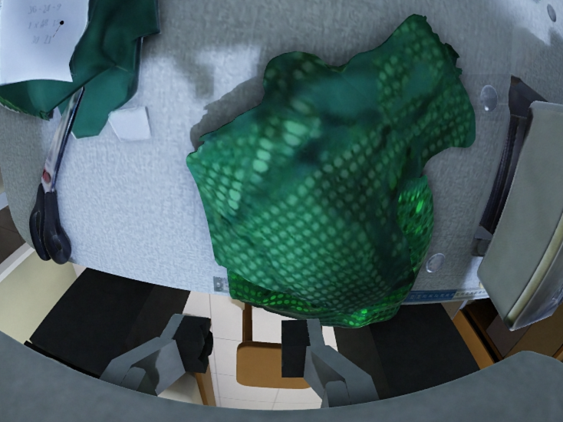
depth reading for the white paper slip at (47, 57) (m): 0.109
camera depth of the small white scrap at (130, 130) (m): 0.177
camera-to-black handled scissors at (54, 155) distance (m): 0.176
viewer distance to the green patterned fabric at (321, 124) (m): 0.151
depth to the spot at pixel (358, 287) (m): 0.208
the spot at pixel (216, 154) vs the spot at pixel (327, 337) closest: spot at pixel (216, 154)
